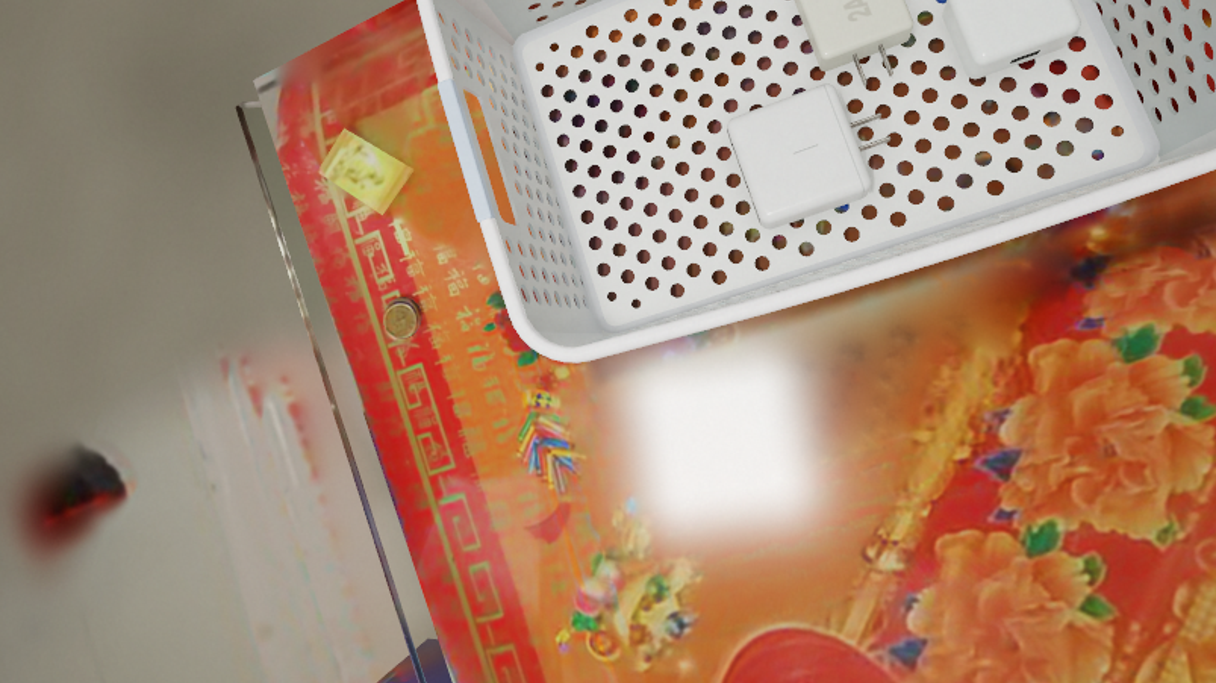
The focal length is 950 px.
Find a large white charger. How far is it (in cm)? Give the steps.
Pixel: (791, 171)
Opposite edges: (794, 95), (834, 207)
Apparent size = √((834 − 794)² + (207 − 95)²) = 119 px
Actual size ≈ 5.8 cm
Depth = focal length × actual size / apparent size = 950 × 5.8 / 119 = 46.3 cm
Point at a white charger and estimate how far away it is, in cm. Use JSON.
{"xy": [985, 38], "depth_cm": 44.1}
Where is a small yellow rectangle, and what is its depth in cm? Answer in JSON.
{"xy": [362, 176], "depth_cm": 58.0}
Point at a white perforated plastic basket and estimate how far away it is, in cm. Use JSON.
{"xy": [1138, 165], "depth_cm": 44.0}
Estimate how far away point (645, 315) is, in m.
0.505
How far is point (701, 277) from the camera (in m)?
0.498
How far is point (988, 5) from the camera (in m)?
0.442
